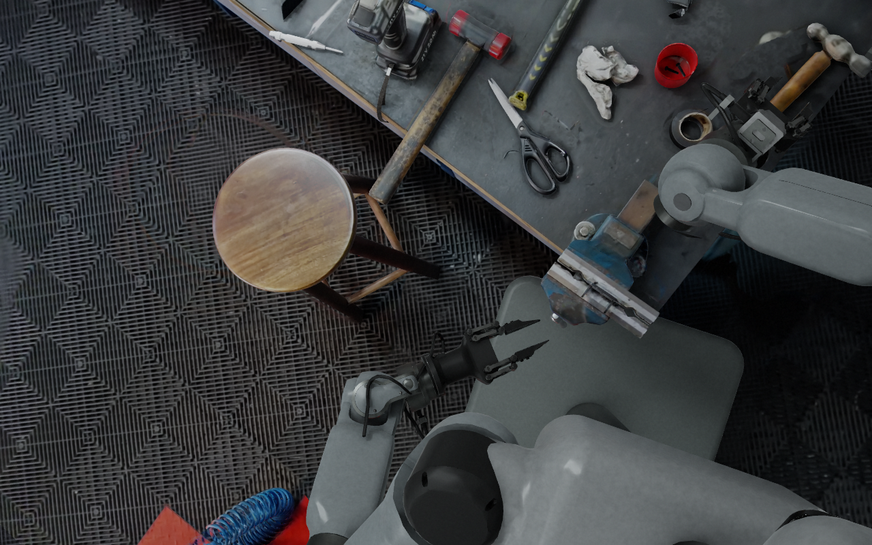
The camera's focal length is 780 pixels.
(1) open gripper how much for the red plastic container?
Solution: 5.6 cm
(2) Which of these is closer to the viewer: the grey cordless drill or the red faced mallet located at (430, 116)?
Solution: The grey cordless drill
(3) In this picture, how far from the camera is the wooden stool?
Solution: 142.1 cm
